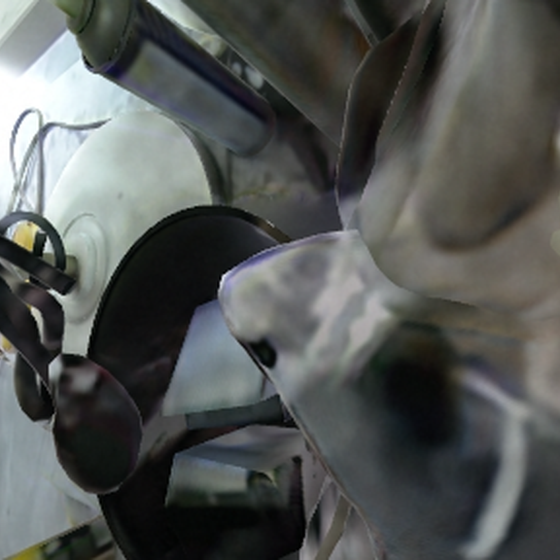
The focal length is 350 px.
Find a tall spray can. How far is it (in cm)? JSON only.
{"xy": [207, 96], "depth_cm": 29.1}
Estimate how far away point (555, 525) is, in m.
0.10
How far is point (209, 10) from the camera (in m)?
0.14
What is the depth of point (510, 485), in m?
0.10
